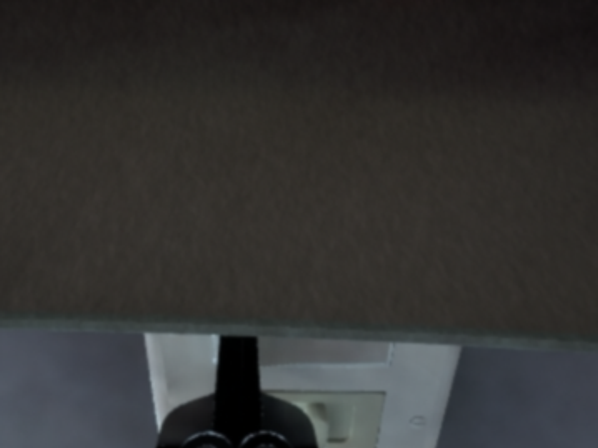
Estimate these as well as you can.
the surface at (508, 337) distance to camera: 71 mm
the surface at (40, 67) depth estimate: 81 mm
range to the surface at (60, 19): 84 mm
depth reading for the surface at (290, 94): 91 mm
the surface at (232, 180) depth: 80 mm
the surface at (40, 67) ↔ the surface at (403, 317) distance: 102 mm
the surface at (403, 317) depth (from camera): 72 mm
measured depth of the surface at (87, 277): 64 mm
